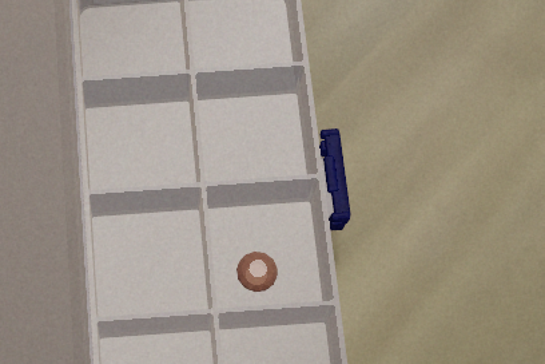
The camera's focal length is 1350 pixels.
Question: Guess how far the salmon-pink gemstone is from the lens.
A) 35 inches
B) 22 inches
C) 55 inches
D) 14 inches
Answer: D

